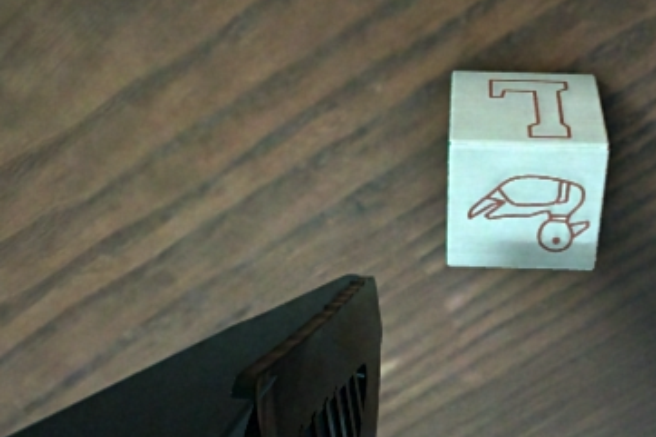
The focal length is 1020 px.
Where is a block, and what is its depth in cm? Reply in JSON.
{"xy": [510, 162], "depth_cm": 19.0}
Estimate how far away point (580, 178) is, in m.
0.192
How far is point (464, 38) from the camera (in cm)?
20.7
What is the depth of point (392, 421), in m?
0.273
